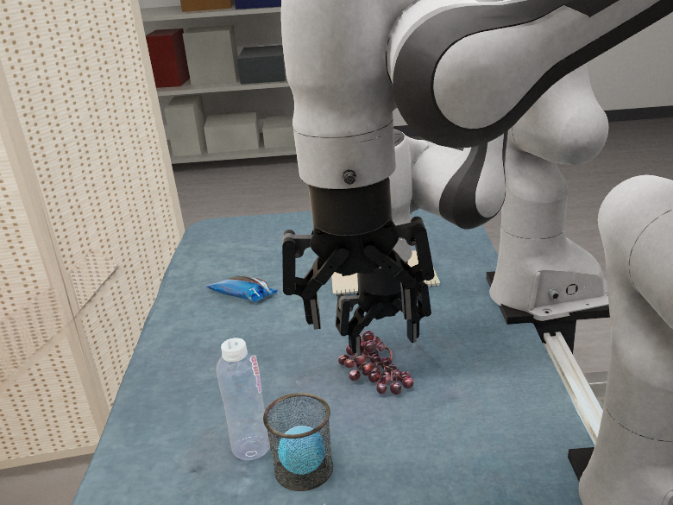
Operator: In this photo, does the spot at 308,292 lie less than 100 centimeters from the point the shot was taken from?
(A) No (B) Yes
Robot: B
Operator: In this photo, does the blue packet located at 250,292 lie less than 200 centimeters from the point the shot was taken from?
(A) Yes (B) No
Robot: A
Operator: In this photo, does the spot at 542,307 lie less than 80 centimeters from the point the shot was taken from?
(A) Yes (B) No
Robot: B
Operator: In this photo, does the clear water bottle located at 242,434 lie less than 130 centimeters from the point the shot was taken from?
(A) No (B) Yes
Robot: B
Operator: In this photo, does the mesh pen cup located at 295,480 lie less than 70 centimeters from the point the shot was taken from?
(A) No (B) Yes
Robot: A
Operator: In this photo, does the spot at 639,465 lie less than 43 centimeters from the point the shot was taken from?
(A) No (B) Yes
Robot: A
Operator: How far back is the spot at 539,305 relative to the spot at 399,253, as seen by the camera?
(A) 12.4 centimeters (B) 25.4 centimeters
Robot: B
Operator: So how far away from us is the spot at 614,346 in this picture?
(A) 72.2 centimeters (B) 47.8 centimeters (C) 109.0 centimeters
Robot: A
